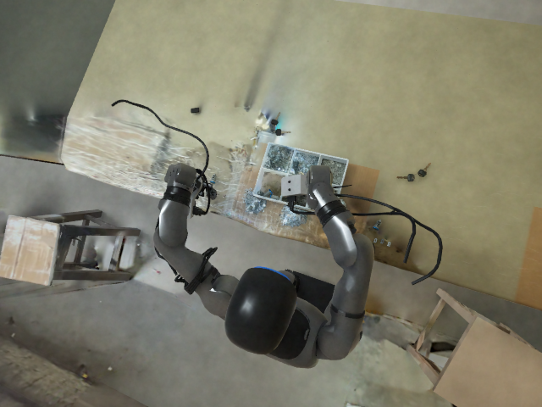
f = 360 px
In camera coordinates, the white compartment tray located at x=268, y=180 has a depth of 108 cm.
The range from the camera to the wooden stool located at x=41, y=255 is 158 cm.
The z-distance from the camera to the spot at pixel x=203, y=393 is 190 cm.
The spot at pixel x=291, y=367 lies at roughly 182 cm from the camera.
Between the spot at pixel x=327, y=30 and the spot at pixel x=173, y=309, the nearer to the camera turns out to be the spot at pixel x=327, y=30.
